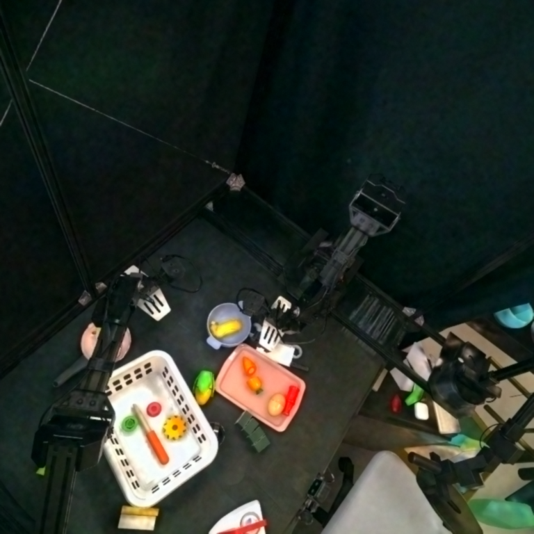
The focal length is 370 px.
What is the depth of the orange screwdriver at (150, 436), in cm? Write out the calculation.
Physical span: about 15.3 cm
Opposite edges: (133, 404), (166, 463)
Span in pixels = sqrt((166 - 133)^2 + (463 - 404)^2) = 68 px
Depth = focal length * physical span / span in pixels = 370 * 15.3 / 68 = 83.2 cm
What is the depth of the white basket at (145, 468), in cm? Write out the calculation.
Physical span: about 27.3 cm
Opposite edges: (115, 370), (181, 485)
Span in pixels = sqrt((181 - 115)^2 + (485 - 370)^2) = 133 px
Depth = focal length * physical span / span in pixels = 370 * 27.3 / 133 = 75.9 cm
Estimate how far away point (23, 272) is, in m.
0.723
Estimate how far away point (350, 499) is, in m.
1.156
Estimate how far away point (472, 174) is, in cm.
82.7
